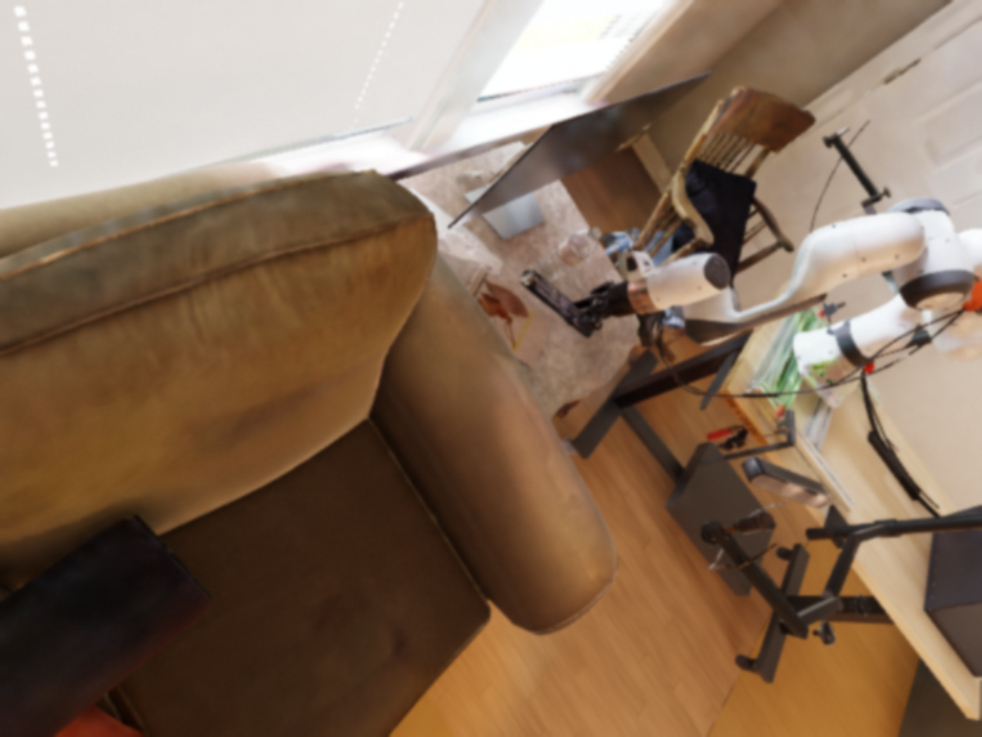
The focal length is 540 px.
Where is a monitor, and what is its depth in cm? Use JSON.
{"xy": [511, 181], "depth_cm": 104.1}
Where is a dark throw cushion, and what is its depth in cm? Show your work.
Position in the image: (77, 628)
Opposite edges: (33, 578), (119, 682)
Apparent size = sqrt((119 - 33)^2 + (682 - 578)^2) = 135 px
True size ≈ 16.3 cm
Distance = focal length * true size / apparent size = 540 * 16.3 / 135 = 65.2 cm
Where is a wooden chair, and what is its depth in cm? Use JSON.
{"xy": [767, 111], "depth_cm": 169.3}
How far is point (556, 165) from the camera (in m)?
1.15
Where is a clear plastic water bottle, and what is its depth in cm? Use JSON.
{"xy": [568, 252], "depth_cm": 127.4}
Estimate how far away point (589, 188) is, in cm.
249.6
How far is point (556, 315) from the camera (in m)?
1.36
